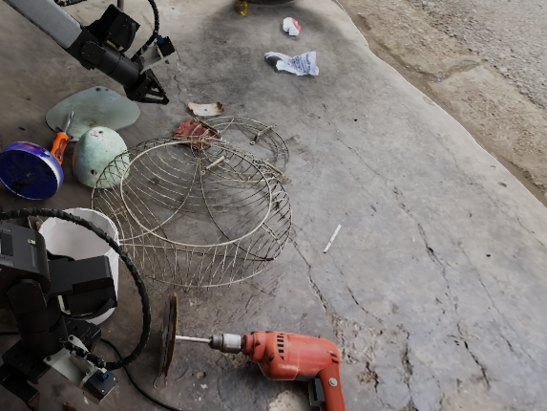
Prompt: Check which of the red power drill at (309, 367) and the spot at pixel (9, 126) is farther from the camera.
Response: spot at pixel (9, 126)

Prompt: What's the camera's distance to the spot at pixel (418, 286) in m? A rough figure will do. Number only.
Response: 1.2

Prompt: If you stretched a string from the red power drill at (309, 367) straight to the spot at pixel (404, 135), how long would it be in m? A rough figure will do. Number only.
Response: 0.8

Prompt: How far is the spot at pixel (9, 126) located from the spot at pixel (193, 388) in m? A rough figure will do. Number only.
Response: 0.7

